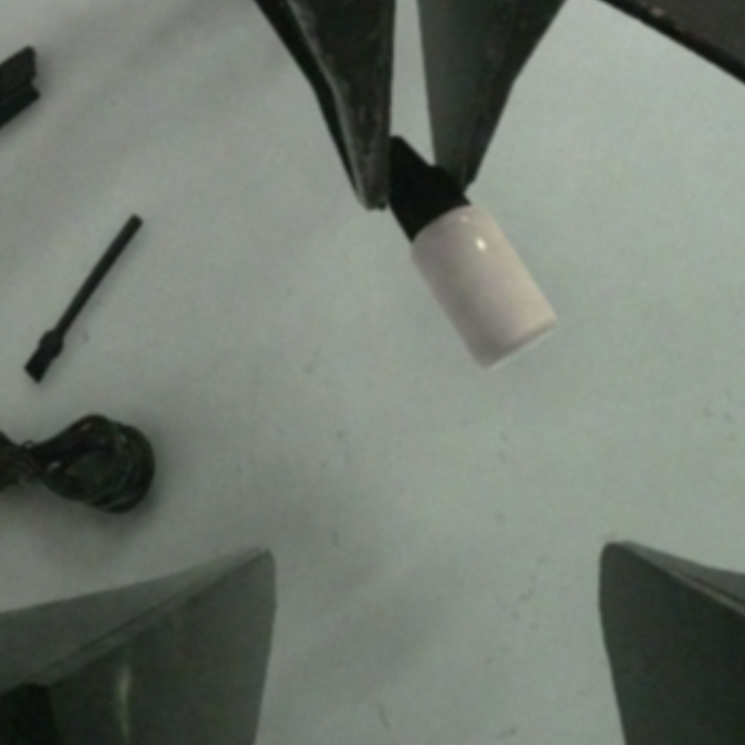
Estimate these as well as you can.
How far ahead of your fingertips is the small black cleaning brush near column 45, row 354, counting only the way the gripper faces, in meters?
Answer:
0.134
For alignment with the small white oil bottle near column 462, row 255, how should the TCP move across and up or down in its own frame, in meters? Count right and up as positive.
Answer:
(0.005, 0.070)
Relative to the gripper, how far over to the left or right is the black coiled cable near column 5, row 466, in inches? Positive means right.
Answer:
-6.3
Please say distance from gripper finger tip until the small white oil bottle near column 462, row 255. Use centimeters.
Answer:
7.2
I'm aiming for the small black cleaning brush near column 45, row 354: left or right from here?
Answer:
left
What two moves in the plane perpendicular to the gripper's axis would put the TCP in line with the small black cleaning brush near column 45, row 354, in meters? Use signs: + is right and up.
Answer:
(-0.158, 0.061)
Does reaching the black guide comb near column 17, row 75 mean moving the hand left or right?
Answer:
left
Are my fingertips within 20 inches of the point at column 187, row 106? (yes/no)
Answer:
Yes
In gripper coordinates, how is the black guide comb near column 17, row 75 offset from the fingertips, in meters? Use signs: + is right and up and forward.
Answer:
(-0.230, 0.222, 0.181)
